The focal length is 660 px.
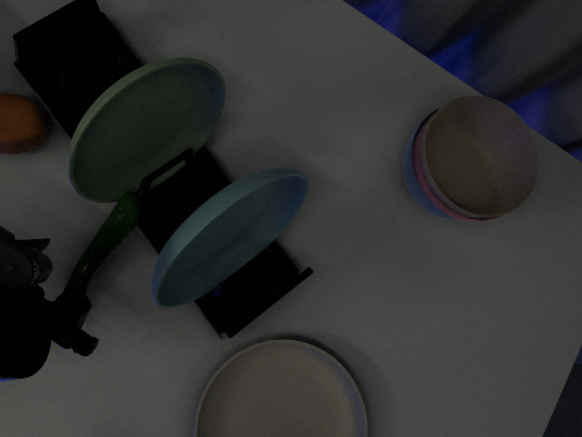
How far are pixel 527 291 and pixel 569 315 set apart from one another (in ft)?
0.221

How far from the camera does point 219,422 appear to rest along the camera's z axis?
741mm

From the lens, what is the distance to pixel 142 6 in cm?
82.1

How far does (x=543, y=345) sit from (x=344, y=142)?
367 millimetres

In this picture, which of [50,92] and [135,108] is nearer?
[135,108]

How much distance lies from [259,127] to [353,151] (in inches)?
4.96

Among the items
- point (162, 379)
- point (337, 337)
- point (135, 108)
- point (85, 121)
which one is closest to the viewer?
point (85, 121)

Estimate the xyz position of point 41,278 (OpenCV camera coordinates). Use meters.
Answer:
(-0.197, 0.047, 0.515)

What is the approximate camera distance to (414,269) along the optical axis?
0.842m

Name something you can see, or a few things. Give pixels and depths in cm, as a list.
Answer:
- blue bowl (429, 204): 79.6 cm
- pink bowl (416, 157): 77.7 cm
- green vegetable (116, 234): 72.0 cm
- beige bowl (477, 130): 84.3 cm
- light blue plate (225, 232): 70.8 cm

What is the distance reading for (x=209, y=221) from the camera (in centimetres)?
58.4

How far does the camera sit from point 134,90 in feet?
2.117

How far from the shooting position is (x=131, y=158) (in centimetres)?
72.9

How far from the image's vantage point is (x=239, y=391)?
0.753 m

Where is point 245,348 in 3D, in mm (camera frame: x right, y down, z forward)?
(-51, 146, 744)

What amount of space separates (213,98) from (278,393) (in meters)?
0.346

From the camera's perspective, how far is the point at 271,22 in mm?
860

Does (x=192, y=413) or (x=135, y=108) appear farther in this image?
(x=192, y=413)
